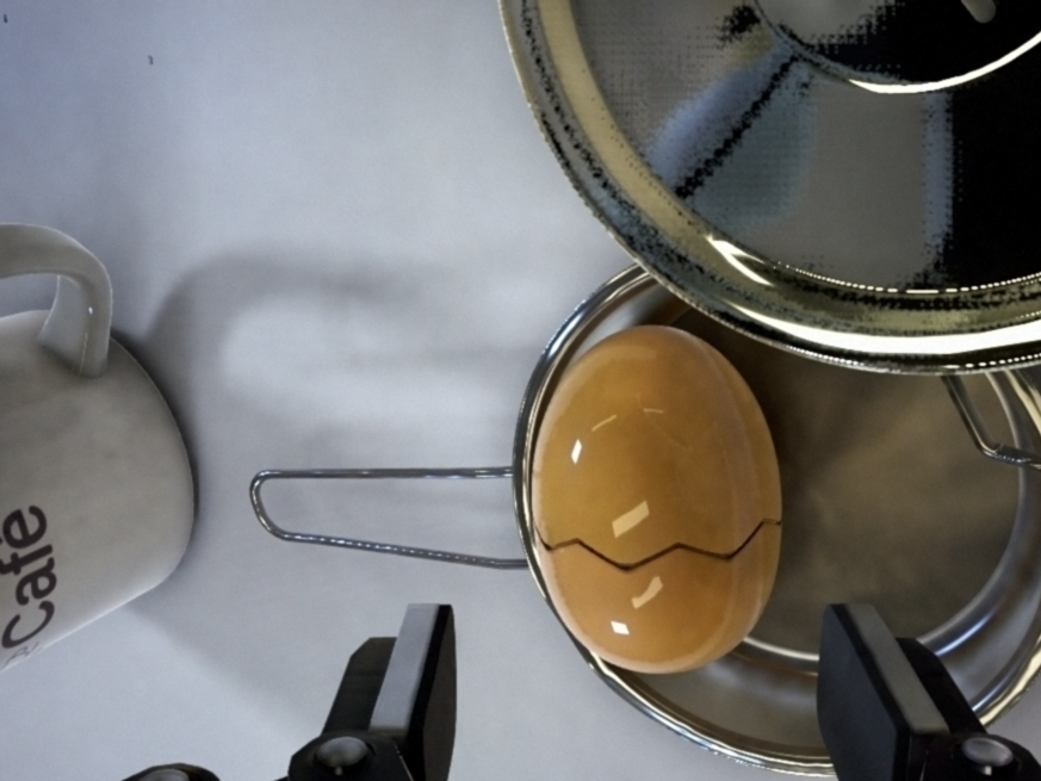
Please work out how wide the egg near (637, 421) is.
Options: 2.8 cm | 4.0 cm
4.0 cm

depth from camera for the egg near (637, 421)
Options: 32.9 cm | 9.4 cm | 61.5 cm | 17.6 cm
17.6 cm

